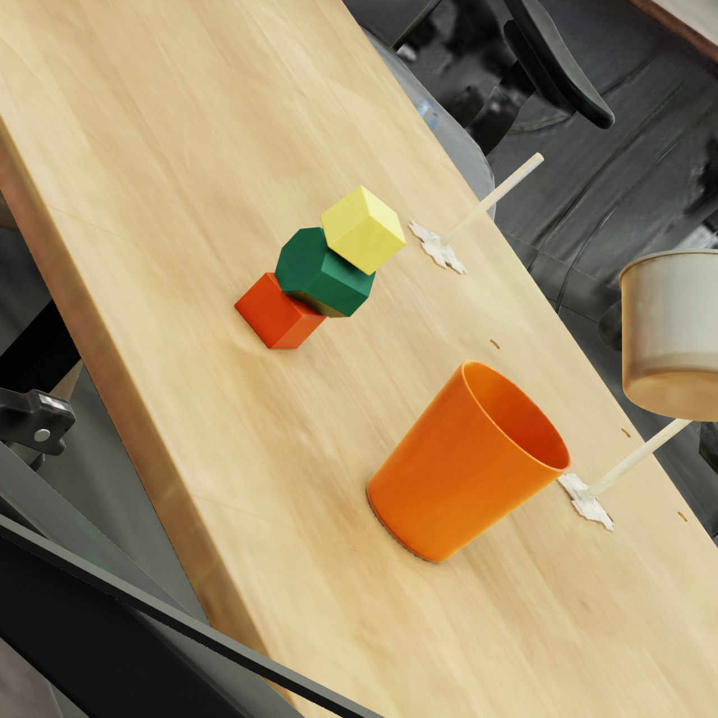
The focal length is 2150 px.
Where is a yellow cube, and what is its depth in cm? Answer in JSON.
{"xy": [344, 225], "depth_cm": 113.3}
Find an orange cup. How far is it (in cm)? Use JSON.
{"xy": [440, 506], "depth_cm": 107.5}
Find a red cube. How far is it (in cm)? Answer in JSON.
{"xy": [281, 311], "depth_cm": 115.0}
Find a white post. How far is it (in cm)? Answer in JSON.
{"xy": [587, 506], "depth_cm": 133.2}
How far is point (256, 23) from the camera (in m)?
1.614
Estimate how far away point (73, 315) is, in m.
1.045
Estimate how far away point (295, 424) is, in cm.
110.6
